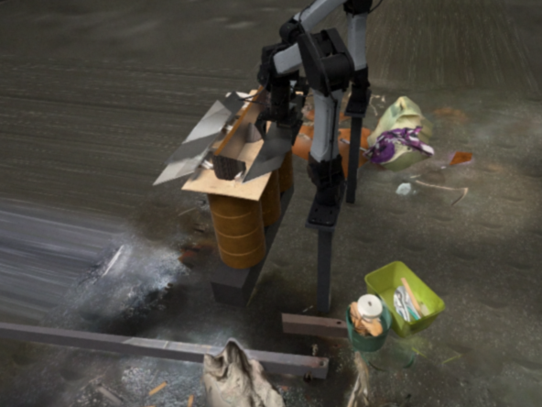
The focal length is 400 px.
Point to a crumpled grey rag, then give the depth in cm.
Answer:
[243, 384], 120.5 cm

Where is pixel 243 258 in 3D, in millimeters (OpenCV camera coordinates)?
(-100, 198, 1431)

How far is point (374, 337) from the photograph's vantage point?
1.249m

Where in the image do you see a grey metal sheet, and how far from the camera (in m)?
(193, 150), 1.305 m

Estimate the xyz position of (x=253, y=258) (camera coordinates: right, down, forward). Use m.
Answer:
(-0.064, 0.197, 1.446)

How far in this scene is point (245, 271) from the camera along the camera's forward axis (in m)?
1.459

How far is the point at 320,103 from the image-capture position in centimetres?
91.2

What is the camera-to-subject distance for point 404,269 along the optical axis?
1.429m

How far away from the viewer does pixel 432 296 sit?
4.379 feet

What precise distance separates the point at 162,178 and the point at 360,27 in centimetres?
83.1

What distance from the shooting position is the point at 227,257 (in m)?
1.444

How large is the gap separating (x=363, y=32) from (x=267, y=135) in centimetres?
49.9

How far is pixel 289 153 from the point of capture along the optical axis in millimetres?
1704

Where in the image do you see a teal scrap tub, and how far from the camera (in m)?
(361, 338), 1.272 m

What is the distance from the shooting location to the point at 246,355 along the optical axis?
1.263 m

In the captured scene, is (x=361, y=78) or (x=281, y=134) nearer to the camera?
(x=281, y=134)

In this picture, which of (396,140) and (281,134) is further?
(396,140)

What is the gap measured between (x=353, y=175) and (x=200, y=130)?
73.3cm

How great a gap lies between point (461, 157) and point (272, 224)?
1.143 meters

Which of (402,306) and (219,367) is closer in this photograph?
(219,367)
